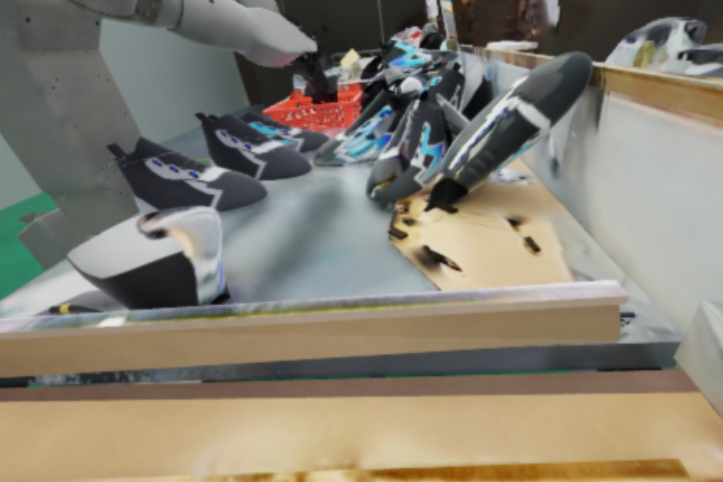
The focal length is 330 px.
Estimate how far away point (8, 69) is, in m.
0.611
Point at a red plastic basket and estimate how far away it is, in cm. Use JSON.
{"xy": [350, 111], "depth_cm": 99.9}
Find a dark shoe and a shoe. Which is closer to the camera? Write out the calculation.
Dark shoe: pixel (400, 156), depth ≈ 52.9 cm
Shoe: pixel (520, 115), depth ≈ 39.6 cm
Depths: 39.6 < 52.9
Closer to the camera: shoe
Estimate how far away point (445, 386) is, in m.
0.231
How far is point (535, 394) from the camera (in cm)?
21.9
